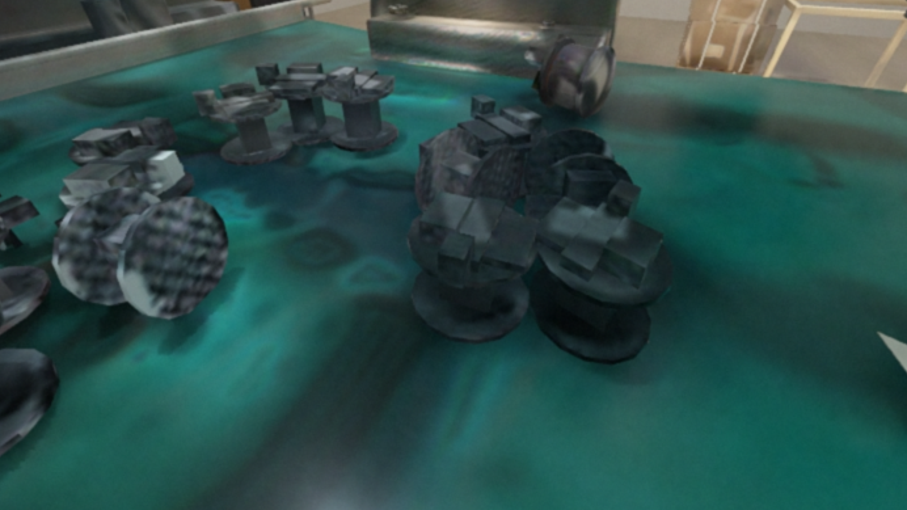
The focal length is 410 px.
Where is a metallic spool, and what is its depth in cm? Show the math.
Pixel: (565, 80)
Endpoints: (538, 68), (611, 86)
Apparent size = √((611 - 538)² + (86 - 68)²) = 75 px
Physical size ≈ 3.7 cm
Depth = focal length · physical size / apparent size = 410 · 3.7 / 75 = 20.2 cm
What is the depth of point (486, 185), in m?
0.111
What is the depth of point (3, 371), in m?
0.085
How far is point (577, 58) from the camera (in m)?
0.186
